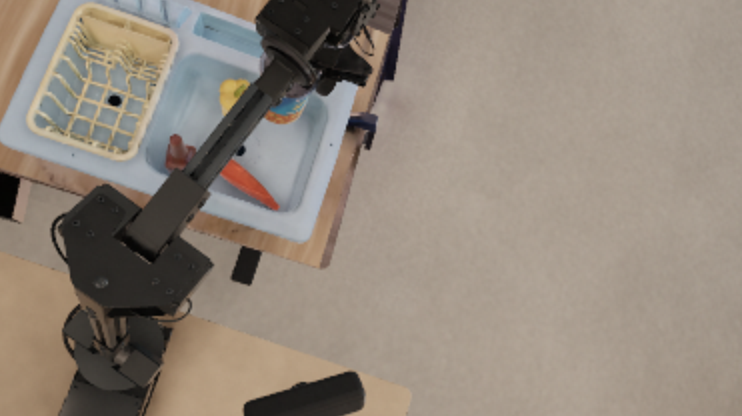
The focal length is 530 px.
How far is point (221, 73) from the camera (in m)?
0.712
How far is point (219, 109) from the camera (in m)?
0.734
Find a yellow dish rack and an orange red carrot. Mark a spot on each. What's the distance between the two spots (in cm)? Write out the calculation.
Yellow dish rack: pixel (145, 45), depth ≈ 67.2 cm
Orange red carrot: pixel (233, 167), depth ≈ 69.5 cm
Offset across the image ≈ 18.7 cm
Depth offset = 69.5 - 67.2 = 2.3 cm
Distance = sqrt(offset across the image^2 + depth offset^2) = sqrt(18.7^2 + 2.3^2) = 18.8 cm
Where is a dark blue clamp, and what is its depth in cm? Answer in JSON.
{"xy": [357, 119], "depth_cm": 75.9}
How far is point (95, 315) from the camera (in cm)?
39.5
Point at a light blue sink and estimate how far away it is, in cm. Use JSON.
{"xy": [195, 115], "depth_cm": 72.5}
